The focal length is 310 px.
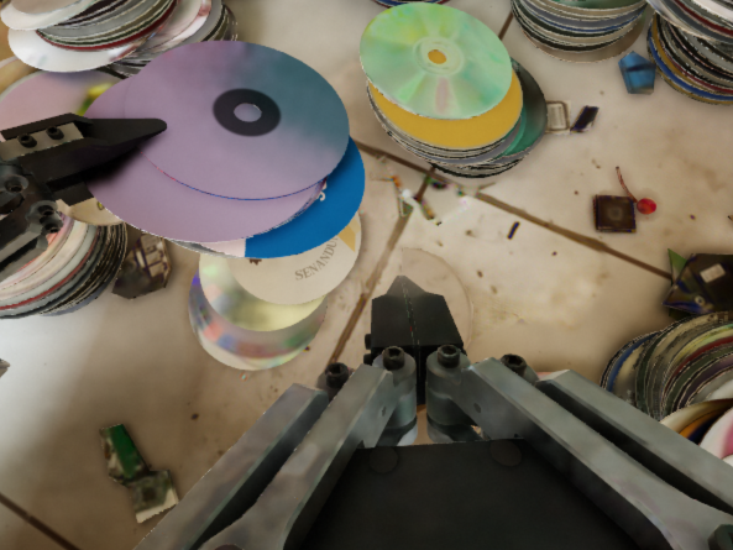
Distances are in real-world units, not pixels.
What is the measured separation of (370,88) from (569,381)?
232 mm

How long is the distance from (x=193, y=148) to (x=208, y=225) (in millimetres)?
46

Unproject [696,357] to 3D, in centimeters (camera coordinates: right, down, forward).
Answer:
(20.8, 5.2, 18.8)

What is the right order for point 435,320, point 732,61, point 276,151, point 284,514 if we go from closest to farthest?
point 284,514, point 435,320, point 276,151, point 732,61

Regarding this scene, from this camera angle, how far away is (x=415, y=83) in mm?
228

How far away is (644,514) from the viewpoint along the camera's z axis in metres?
0.034

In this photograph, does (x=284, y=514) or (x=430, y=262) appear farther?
(x=430, y=262)

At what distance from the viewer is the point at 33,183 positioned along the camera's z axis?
151mm

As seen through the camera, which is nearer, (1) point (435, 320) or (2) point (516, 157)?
(1) point (435, 320)

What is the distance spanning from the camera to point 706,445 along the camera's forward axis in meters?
0.158

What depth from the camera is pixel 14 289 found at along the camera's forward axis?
23.8 cm

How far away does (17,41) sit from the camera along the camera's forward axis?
261mm

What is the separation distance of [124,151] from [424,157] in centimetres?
17.8

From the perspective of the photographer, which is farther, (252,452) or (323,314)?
(323,314)

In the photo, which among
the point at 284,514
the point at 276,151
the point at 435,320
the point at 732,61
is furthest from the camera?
the point at 732,61

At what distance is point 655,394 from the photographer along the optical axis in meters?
0.199

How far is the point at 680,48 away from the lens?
250 millimetres

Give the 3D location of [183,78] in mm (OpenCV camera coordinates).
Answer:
(-104, -113, 183)

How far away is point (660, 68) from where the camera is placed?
0.888ft

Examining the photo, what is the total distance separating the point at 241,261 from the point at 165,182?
11.6 centimetres

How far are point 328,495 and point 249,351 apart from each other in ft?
0.765

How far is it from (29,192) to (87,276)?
0.129 meters

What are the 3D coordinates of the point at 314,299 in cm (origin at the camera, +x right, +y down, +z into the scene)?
(-4.2, 2.1, 25.8)
